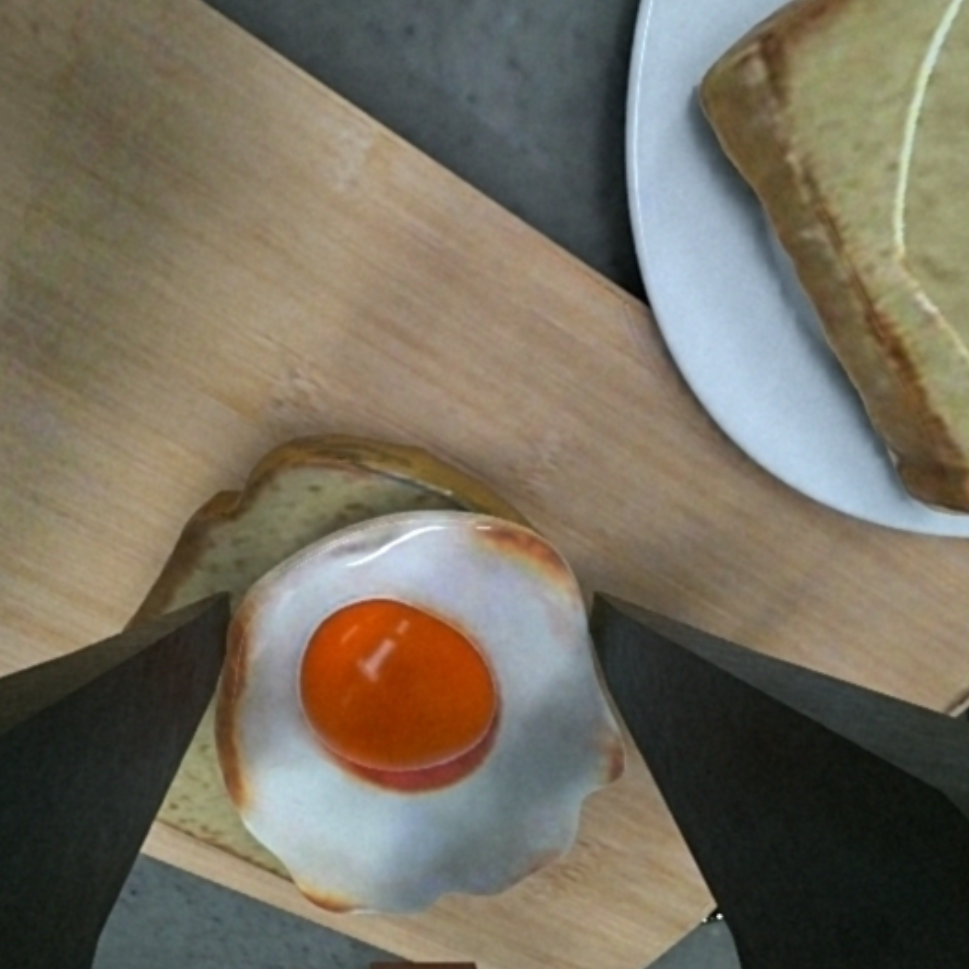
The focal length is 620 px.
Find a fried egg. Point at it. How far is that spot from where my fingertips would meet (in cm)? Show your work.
Where the fingertips would meet: at (411, 605), depth ≈ 13.2 cm
Fried egg: at (452, 741), depth ≈ 12.5 cm
Forward = object depth - fingertip depth = 12.5 - 13.2 = -0.7 cm
Right of the fingertips ≈ 0.8 cm
Down from the fingertips ≈ 2.6 cm
Total distance = √(forward² + right² + down²) = √((-0.7)² + 0.8² + 2.6²) = 2.8 cm
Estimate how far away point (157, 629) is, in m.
0.104
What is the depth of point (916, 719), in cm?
7.1
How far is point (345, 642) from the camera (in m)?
0.119
